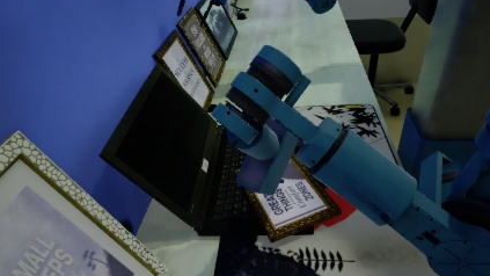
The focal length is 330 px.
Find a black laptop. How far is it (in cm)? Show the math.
Pixel: (169, 145)
Endpoints: (127, 109), (253, 209)
Size in the image = √((253 - 127)² + (209 - 109)²) = 161 px
Physical size ≈ 32.5 cm
Depth = focal length · physical size / size in the image = 330 · 32.5 / 161 = 66.6 cm
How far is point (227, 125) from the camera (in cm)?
35.0
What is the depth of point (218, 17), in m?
1.416
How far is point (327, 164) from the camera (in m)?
0.345
